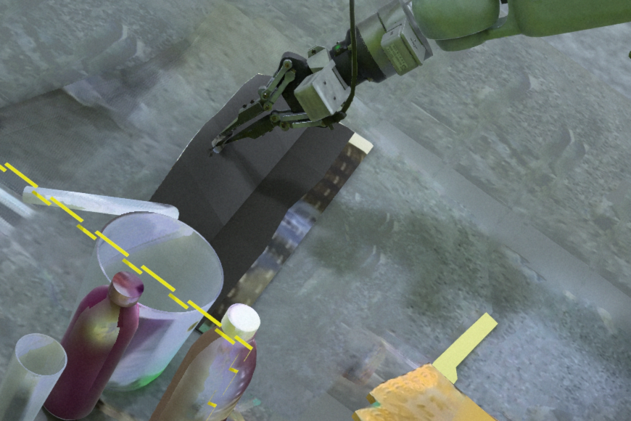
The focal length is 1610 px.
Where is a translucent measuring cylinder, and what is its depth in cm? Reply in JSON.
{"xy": [34, 361], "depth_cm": 143.0}
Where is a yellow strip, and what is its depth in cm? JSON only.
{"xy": [445, 363], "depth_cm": 175.9}
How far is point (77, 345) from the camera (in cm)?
142.8
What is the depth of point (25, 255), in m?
1.63
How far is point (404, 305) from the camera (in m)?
1.80
